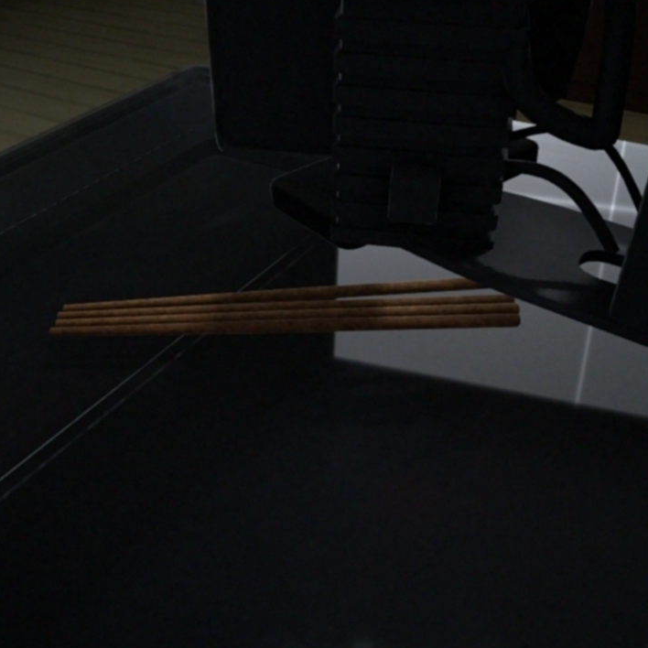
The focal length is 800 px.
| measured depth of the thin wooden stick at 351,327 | 40.2 cm |
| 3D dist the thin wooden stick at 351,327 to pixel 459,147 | 21.7 cm |
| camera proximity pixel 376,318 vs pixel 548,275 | pixel 548,275 |
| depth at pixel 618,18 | 16.8 cm |
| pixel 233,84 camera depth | 23.9 cm |
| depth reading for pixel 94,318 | 42.1 cm |
